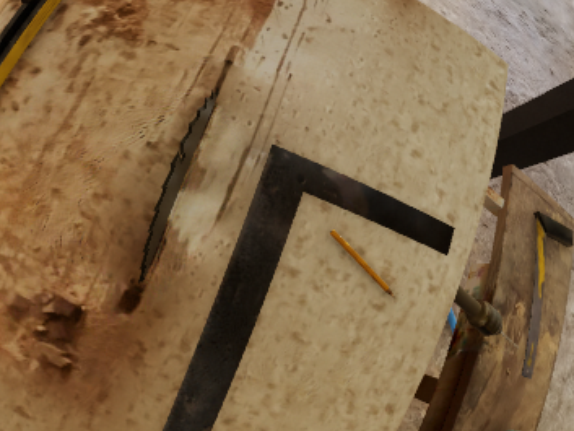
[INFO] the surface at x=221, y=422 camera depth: 42.3 cm
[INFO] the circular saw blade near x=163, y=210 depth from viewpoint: 39.5 cm
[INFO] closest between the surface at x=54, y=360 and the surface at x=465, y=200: the surface at x=54, y=360
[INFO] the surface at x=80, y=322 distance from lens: 39.3 cm
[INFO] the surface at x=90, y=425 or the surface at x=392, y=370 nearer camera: the surface at x=90, y=425
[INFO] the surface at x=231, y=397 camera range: 42.9 cm
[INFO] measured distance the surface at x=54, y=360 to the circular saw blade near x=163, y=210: 21.1 cm
